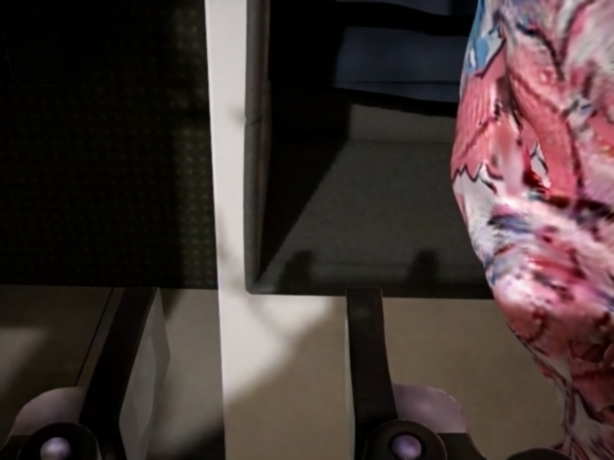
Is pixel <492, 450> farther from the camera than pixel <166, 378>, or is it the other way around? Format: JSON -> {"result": "pixel <166, 378>"}
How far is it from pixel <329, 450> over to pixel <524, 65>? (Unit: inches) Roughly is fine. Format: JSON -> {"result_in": 16}
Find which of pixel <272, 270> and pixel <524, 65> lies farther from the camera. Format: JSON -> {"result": "pixel <272, 270>"}
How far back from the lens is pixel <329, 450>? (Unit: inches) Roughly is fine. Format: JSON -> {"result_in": 20}
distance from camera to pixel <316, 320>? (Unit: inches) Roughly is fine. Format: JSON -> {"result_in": 17}
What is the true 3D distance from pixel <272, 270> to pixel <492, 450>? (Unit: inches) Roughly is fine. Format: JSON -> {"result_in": 13}
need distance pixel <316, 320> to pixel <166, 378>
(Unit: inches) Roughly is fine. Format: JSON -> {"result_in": 33}
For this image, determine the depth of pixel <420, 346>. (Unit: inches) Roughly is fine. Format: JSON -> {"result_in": 18}
